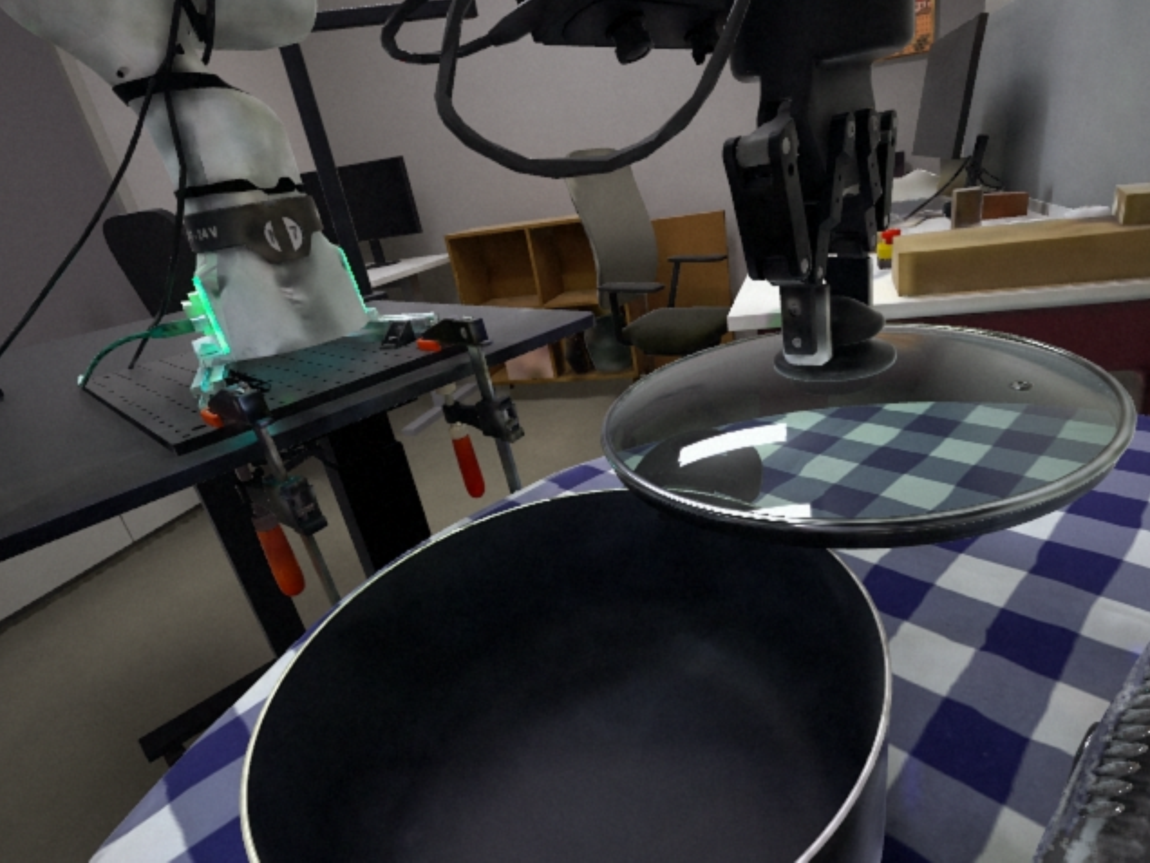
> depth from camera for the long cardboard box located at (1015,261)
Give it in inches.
41.1 inches
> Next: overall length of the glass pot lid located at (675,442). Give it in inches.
9.1 inches
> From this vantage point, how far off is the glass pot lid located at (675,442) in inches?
11.3 inches
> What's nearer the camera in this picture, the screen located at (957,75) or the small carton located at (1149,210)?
The small carton
